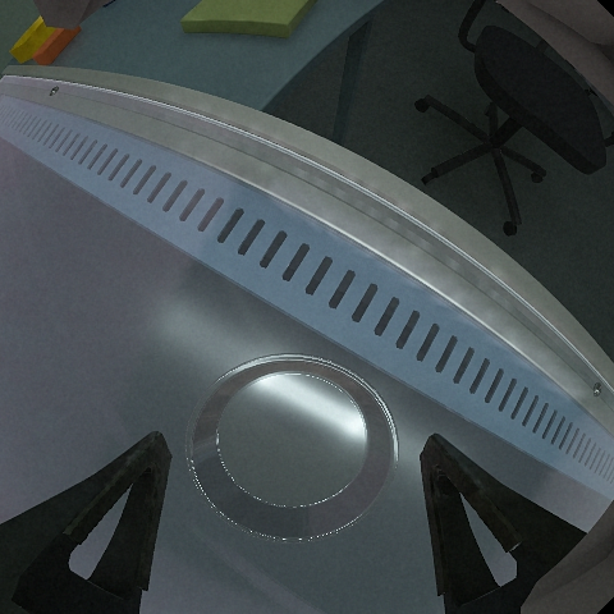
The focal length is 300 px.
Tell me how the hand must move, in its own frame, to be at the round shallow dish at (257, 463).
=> The fingertips will meet the round shallow dish at (257, 463) after a gripper-frame move of 1.5 cm to the left, 1.5 cm down and 0.6 cm forward.
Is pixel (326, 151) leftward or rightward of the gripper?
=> Going by the photo, right.
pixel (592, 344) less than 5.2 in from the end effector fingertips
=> No
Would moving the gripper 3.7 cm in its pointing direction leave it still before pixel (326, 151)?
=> Yes
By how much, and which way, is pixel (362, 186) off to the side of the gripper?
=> Roughly 2.8 cm to the right for pixel (362, 186).
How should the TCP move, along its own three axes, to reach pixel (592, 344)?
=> In the tool frame, the offset from the fingertips to pixel (592, 344) is 17.6 cm to the right, 1.9 cm up and 3.2 cm forward.
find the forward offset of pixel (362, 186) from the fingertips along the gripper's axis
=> It's 6.8 cm.
